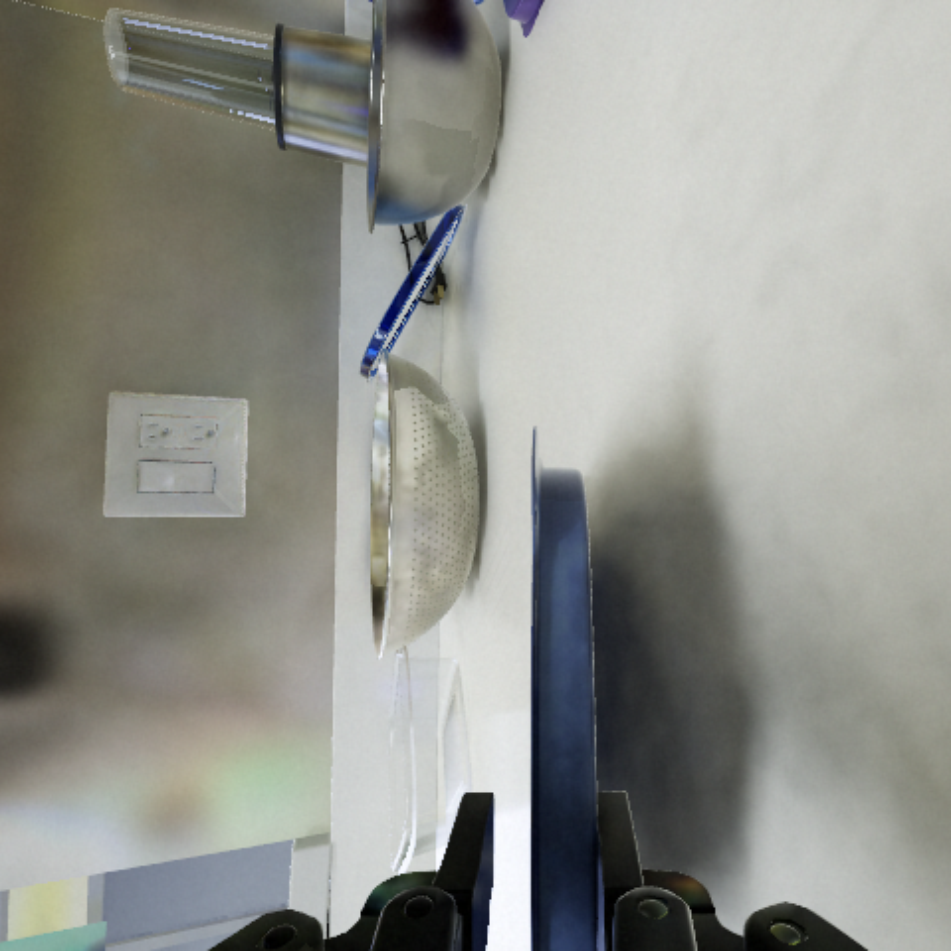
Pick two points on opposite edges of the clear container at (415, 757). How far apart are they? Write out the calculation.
Real size ≈ 18.5 cm
Edge pixels: (430, 656), (430, 851)
Apparent size = 851 - 656 = 195 px
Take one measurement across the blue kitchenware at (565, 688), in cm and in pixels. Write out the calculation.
Real size ≈ 1.3 cm
Edge pixels: (531, 688), (594, 688)
Apparent size = 594 - 531 = 63 px
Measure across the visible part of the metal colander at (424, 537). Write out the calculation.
Real size ≈ 20.9 cm
Edge pixels: (424, 370), (424, 633)
Apparent size = 633 - 370 = 263 px
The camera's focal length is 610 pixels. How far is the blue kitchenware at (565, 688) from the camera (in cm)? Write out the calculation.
Distance = focal length · real size / apparent size = 610 · 1.3 / 63 = 12.6 cm
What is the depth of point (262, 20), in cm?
60.4
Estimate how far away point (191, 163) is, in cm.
62.9
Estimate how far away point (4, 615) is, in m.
0.563
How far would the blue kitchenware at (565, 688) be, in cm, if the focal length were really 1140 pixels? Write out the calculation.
Distance = focal length · real size / apparent size = 1140 · 1.3 / 63 = 23.5 cm
